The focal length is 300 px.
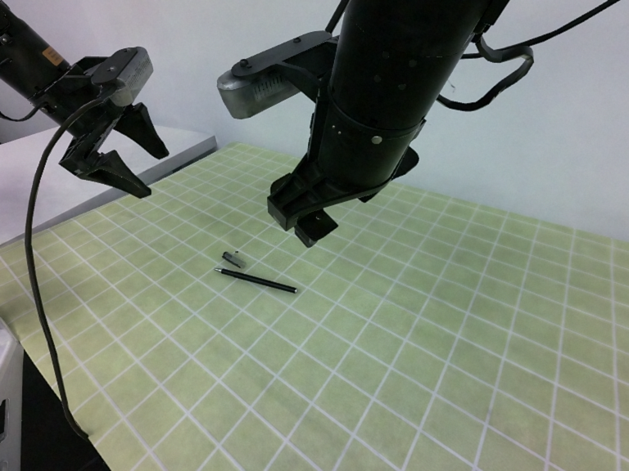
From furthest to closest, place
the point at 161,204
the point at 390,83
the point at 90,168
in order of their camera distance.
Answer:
the point at 161,204 → the point at 90,168 → the point at 390,83

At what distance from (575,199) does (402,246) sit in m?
0.28

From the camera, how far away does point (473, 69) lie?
448mm

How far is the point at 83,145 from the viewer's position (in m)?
0.32

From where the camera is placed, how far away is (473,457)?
25.6 cm

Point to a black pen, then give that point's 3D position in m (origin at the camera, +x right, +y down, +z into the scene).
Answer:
[266,283], at (-0.066, 0.066, 0.413)

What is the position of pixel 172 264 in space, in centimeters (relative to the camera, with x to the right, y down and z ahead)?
(-22.0, 4.5, 46.2)

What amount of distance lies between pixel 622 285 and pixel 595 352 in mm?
135

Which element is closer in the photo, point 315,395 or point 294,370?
point 315,395

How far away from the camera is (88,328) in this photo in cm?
37.7

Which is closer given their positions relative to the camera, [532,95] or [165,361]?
[165,361]

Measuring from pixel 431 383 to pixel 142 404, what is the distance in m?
0.29

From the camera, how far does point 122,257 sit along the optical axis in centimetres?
47.9

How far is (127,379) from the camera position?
0.32 m

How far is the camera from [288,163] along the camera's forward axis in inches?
28.40

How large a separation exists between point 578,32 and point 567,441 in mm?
456

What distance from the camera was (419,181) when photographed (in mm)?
597

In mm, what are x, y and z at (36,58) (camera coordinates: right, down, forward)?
(-265, -169, 285)
